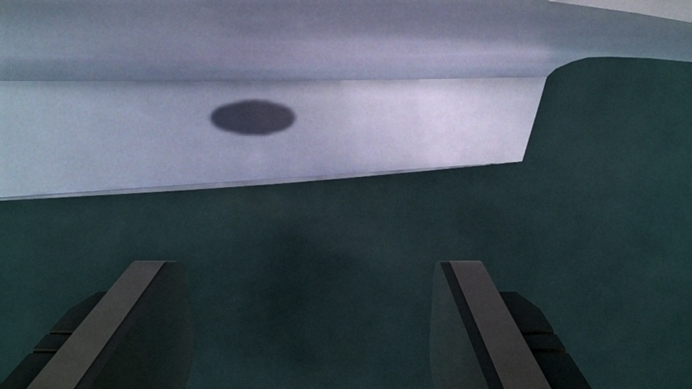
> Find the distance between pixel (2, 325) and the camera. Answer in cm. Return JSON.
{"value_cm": 13.3}
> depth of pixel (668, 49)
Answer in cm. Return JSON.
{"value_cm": 4.7}
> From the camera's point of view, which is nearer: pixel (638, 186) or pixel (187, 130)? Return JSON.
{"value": "pixel (187, 130)"}
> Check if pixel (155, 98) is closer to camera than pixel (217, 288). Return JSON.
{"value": true}
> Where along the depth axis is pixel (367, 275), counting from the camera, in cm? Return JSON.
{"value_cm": 14.5}
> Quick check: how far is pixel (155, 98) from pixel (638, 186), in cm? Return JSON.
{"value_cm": 12.8}
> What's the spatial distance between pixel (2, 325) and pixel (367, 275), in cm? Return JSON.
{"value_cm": 9.2}
